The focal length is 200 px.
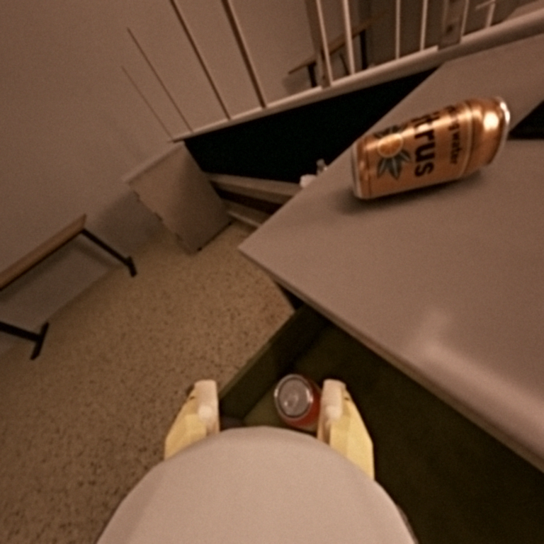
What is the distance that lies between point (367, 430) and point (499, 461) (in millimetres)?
147

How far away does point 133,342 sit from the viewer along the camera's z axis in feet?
5.50

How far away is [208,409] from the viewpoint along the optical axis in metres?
0.11

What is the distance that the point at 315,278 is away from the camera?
20.1cm

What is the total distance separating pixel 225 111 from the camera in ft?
3.71

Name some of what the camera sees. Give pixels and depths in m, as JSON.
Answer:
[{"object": "orange can", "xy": [472, 132], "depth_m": 0.164}, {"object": "red drink can", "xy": [301, 396], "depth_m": 0.279}]

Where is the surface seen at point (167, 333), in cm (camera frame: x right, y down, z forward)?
(-81.6, 48.4, 156.8)

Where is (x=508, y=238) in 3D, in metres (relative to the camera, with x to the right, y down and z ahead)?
(0.177, -0.025, 0.150)

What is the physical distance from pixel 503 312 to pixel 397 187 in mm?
142

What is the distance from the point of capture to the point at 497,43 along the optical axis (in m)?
0.38

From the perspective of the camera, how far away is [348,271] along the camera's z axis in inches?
7.46

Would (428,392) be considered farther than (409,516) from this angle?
Yes

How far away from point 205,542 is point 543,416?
0.15 meters

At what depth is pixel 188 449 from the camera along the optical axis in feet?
0.22

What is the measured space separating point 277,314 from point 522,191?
45.44 inches

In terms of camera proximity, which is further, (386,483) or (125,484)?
(125,484)

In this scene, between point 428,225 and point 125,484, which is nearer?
point 428,225

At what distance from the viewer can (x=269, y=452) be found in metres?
0.06
